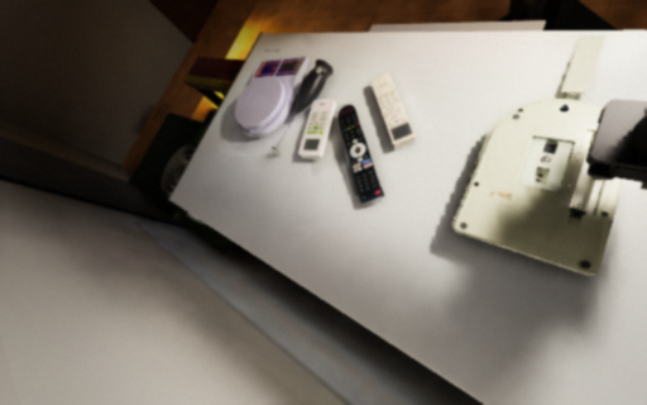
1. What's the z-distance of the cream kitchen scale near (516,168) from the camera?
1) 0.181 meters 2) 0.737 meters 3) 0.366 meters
3)
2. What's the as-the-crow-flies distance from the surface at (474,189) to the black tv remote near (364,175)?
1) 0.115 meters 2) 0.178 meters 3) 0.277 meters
2)
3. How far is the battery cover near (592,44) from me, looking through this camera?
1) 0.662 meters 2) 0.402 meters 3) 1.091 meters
2)
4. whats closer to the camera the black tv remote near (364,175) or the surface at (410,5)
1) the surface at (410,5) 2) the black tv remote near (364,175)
2)
